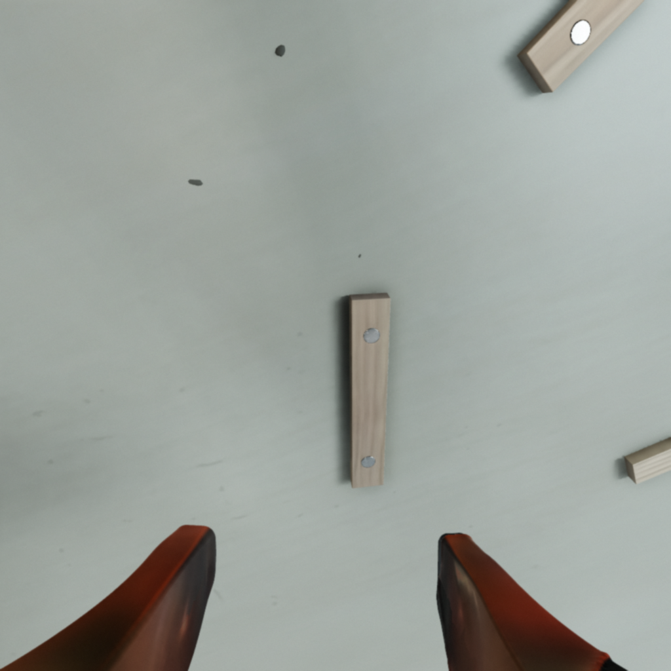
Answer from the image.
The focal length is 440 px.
How far are the point at <339, 269> and the brown wooden stick @ <538, 58> from each other in centimeters?

10.5 cm.

how far is it the point at <381, 555> to the point at <514, 456>
Answer in centimeters.

10.3 cm.

Less than 44 cm between the lens and the point at <558, 603>? Yes or no?

Yes.

does the camera sit more than 30 cm from the brown wooden stick @ <538, 58>
Yes or no?

No.

Let me know the depth of the point at <234, 531>. Answer in centimeters.

25.2 cm.

I'd like the distance from the camera to the plain light wooden stick @ <652, 465>. Answer in centimeters.

25.8 cm.

